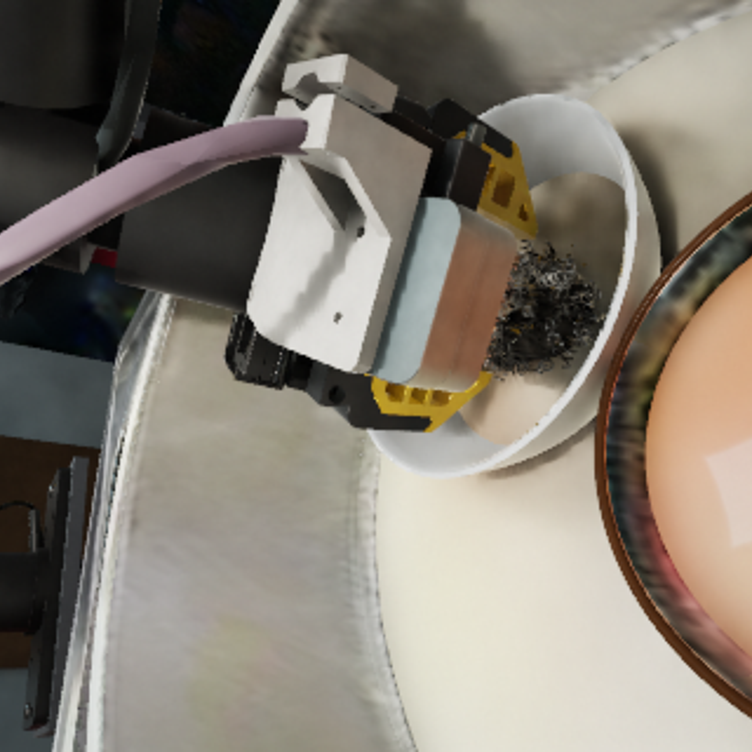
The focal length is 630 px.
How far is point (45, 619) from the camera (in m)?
0.479
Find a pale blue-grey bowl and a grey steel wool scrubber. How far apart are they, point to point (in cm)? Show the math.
Pale blue-grey bowl: at (565, 125), depth ≈ 21.5 cm
Grey steel wool scrubber: at (546, 332), depth ≈ 21.9 cm
Offset in the image plane ≈ 7.1 cm
Depth offset = 21.9 − 21.5 = 0.4 cm
Straight-line distance = √(offset in the image plane² + depth offset²) = √(7.1² + 0.4²) = 7.1 cm
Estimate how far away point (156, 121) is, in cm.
18.7
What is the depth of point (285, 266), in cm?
16.2
